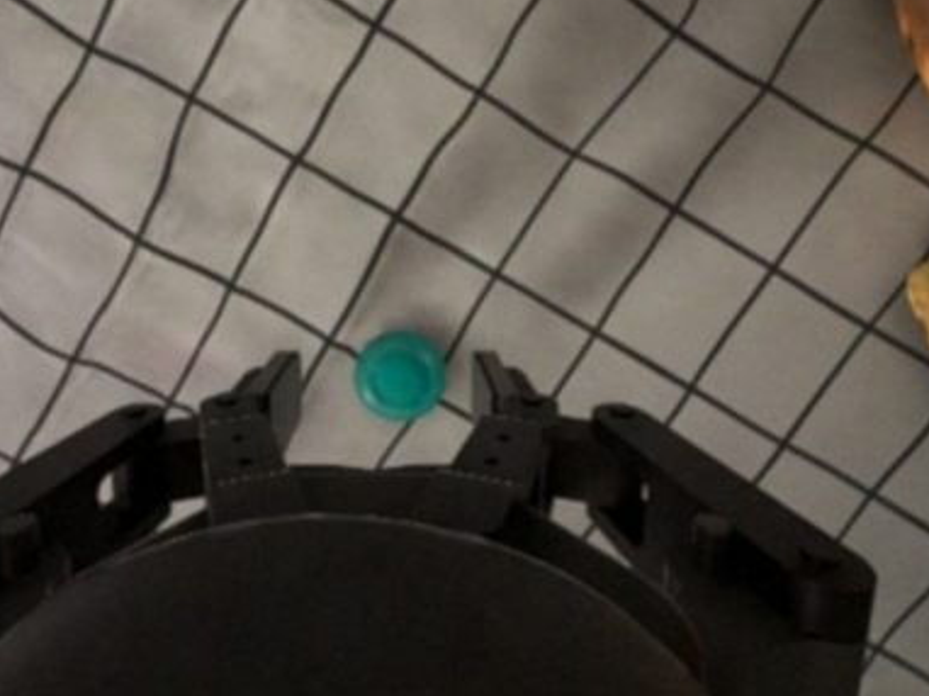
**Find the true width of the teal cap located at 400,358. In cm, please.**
Approx. 3.0 cm.

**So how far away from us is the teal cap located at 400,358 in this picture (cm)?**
Approx. 18.2 cm.

